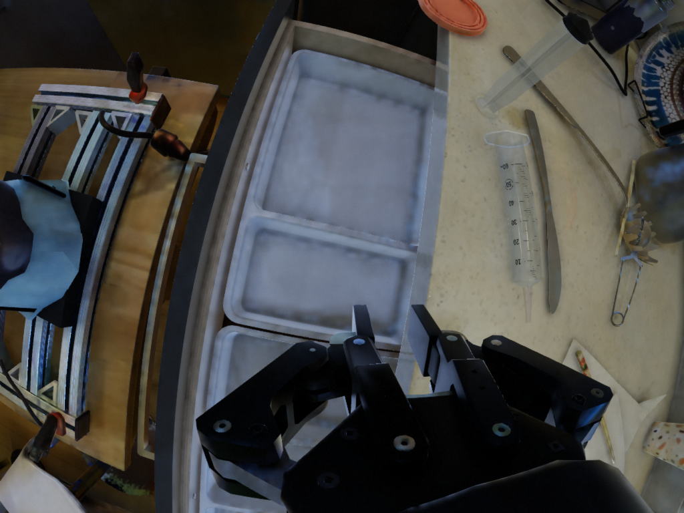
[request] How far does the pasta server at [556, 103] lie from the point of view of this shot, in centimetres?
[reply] 30.1 centimetres
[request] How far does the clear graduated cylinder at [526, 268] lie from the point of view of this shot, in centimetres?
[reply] 24.3 centimetres
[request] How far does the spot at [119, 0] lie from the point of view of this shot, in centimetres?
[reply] 50.8 centimetres
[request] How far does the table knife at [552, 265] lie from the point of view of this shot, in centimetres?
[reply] 27.5 centimetres
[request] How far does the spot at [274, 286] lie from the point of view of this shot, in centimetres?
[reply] 38.1 centimetres
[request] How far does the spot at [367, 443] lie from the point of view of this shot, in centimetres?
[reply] 7.2 centimetres
